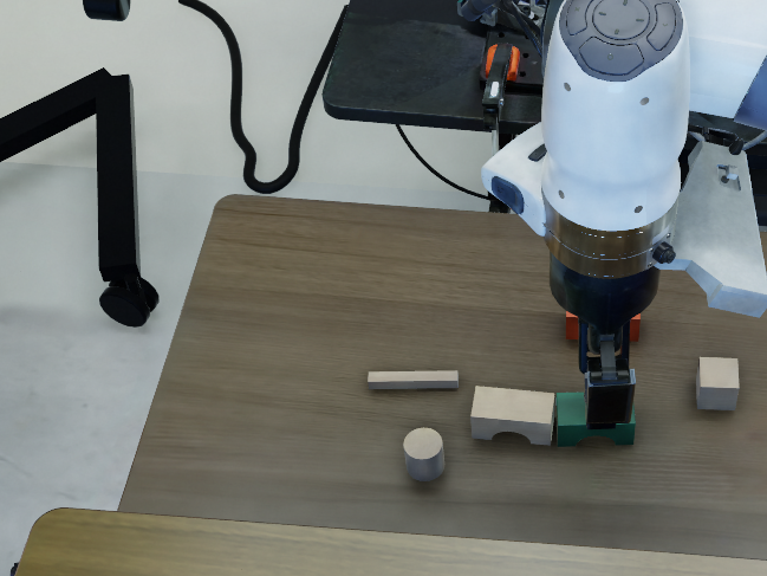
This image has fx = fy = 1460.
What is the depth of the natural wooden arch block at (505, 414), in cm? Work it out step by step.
True size ~ 6.3 cm
Edges: (471, 411), (554, 419)
Apparent size = sqrt((554 - 471)**2 + (419 - 411)**2) = 83 px
Distance = focal length * true size / apparent size = 1460 * 6.3 / 83 = 110.8 cm
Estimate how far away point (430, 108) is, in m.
1.315
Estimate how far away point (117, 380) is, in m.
2.009
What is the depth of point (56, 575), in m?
0.895
